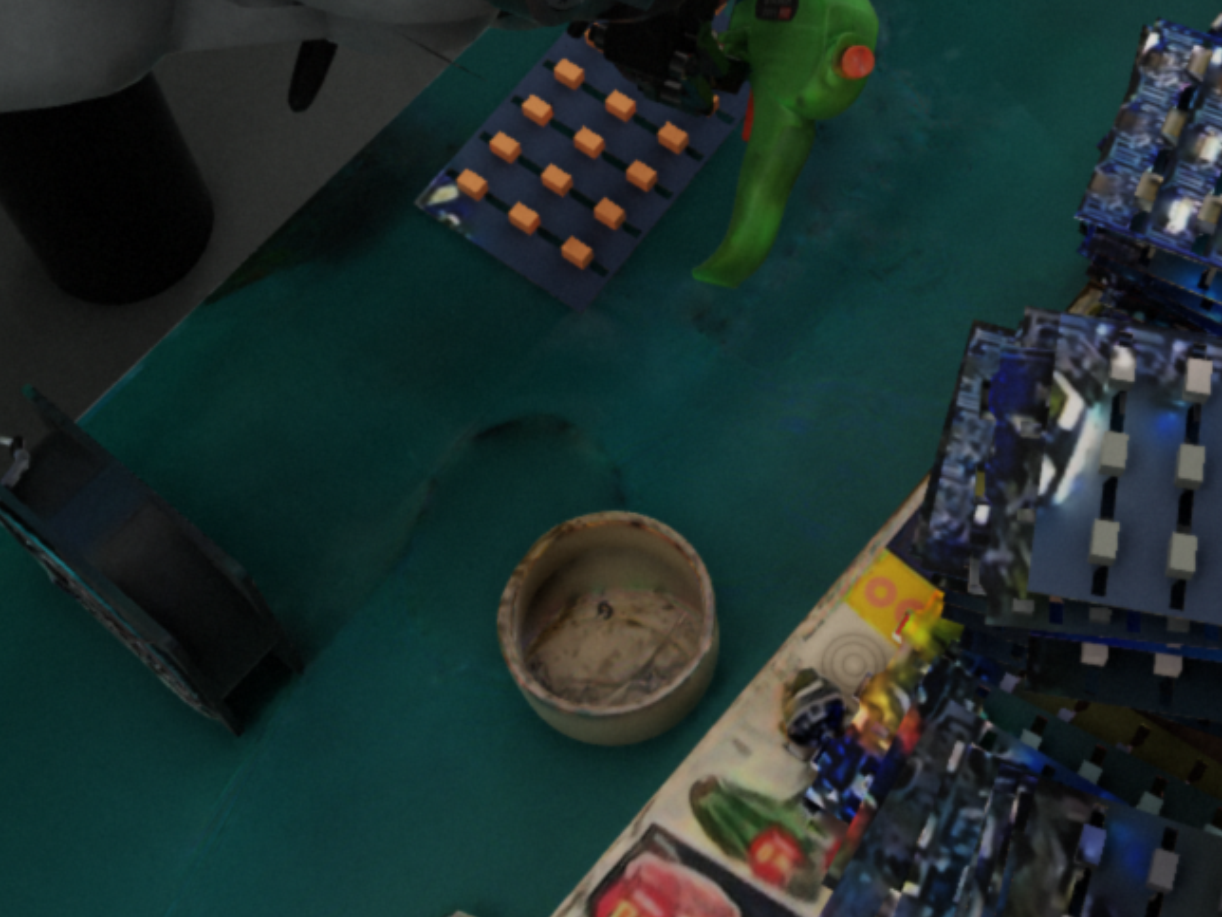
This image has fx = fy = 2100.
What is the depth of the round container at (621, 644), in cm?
82.4
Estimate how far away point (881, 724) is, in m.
0.802
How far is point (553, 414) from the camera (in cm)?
90.5
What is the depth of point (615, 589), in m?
0.860
